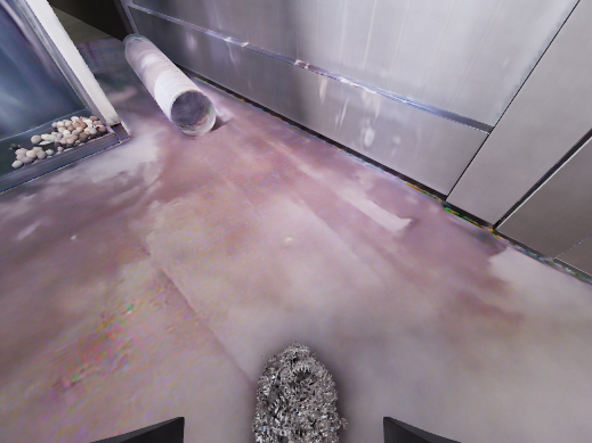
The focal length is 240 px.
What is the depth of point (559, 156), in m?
0.17
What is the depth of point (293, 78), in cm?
30.2
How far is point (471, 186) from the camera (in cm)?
22.3
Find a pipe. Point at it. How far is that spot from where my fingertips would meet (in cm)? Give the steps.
Where the fingertips would meet: pixel (283, 432), depth ≈ 10.8 cm
Pipe: pixel (181, 108), depth ≈ 39.9 cm
Forward = object depth - fingertip depth = 39.9 - 10.8 = 29.1 cm
Right of the fingertips ≈ -18.9 cm
Down from the fingertips ≈ -29.2 cm
Total distance = √(forward² + right² + down²) = √(29.1² + (-18.9)² + (-29.2)²) = 45.4 cm
